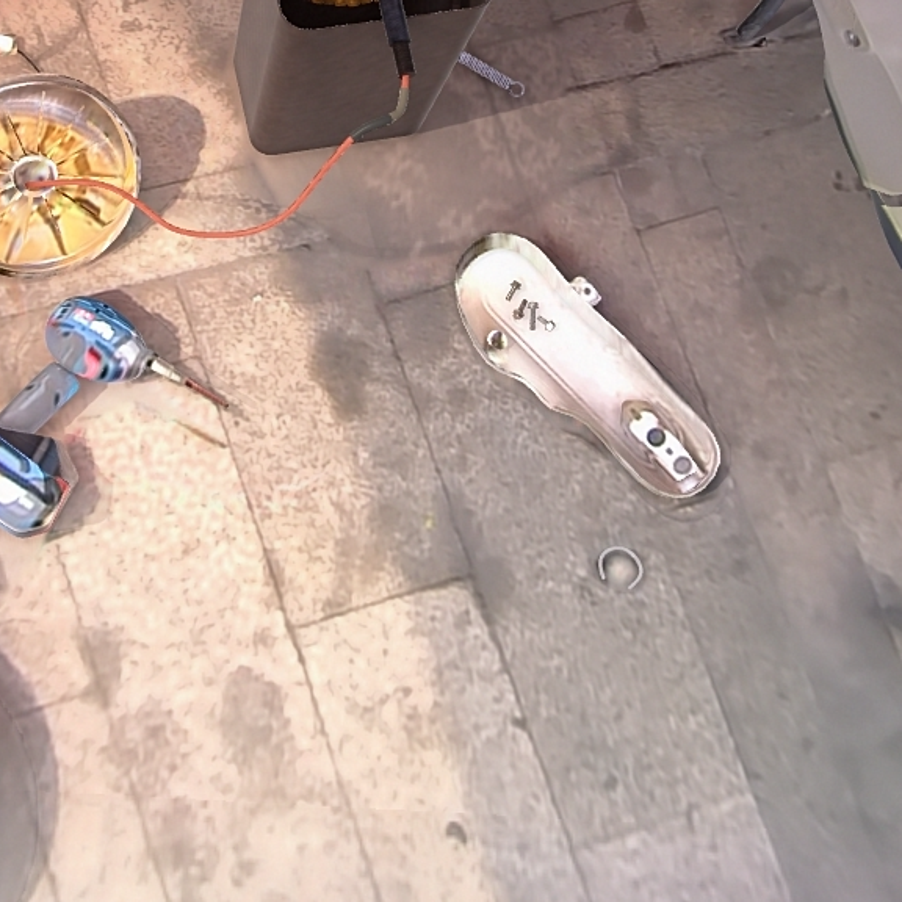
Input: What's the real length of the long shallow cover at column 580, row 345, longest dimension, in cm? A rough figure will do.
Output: Around 35 cm long.
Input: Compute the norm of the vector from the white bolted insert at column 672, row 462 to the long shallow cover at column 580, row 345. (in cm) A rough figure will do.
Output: About 16 cm.
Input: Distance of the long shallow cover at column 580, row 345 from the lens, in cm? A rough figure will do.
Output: About 237 cm from the camera.
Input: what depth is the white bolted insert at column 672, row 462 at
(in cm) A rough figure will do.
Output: Close to 234 cm.
